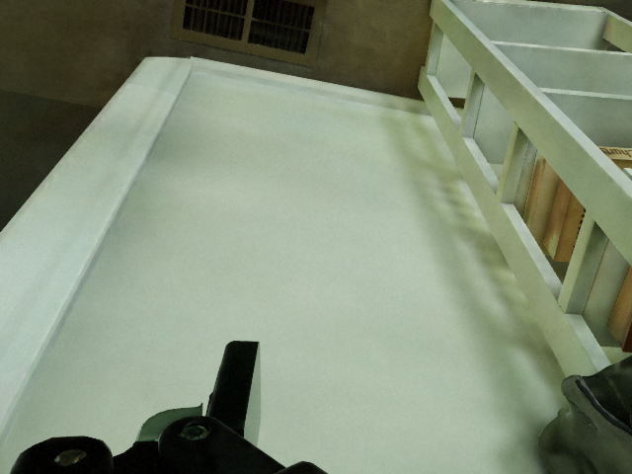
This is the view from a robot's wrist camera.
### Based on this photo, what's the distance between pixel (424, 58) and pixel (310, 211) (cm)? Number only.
63

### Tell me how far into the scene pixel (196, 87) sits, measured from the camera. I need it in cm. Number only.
124

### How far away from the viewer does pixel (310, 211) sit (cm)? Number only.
86

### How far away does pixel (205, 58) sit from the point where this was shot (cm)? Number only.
135

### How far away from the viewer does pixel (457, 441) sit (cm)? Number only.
54

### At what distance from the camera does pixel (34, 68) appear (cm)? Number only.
134

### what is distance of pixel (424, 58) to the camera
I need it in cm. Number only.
136

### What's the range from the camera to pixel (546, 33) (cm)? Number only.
128

